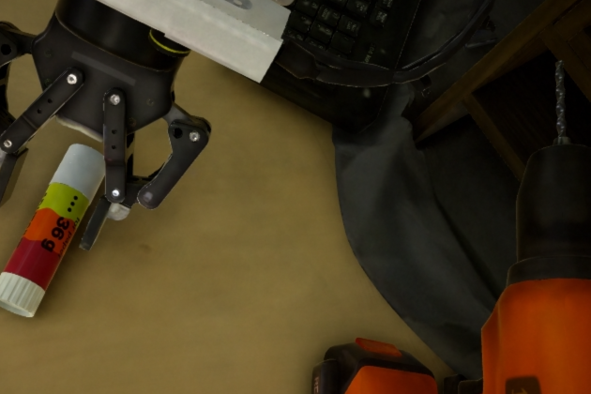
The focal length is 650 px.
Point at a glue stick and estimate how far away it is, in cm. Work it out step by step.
Location: (23, 284)
Edges: (9, 310), (70, 186)
Apparent size = √((70 - 9)² + (310 - 186)²) = 138 px
Actual size ≈ 8.6 cm
Distance = focal length × actual size / apparent size = 650 × 8.6 / 138 = 40.5 cm
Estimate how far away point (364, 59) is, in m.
0.521
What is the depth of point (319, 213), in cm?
49.2
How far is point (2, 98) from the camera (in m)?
0.388
